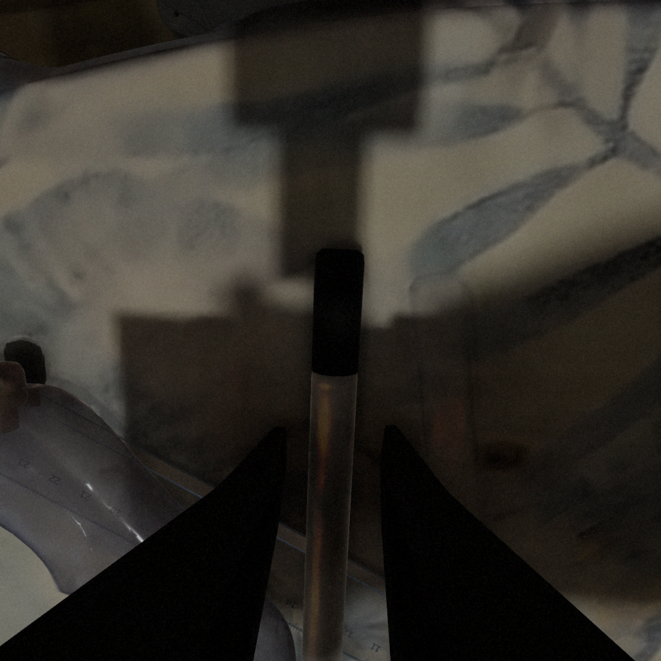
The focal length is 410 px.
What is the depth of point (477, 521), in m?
0.065
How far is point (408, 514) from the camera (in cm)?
7.3
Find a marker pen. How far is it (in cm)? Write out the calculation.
Pixel: (328, 577)
Edges: (308, 454), (353, 455)
Size in pixels = sqrt((353 - 308)**2 + (455 - 454)**2) = 45 px
True size ~ 1.2 cm
Depth = focal length * true size / size in pixels = 410 * 1.2 / 45 = 10.9 cm
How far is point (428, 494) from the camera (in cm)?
7.2
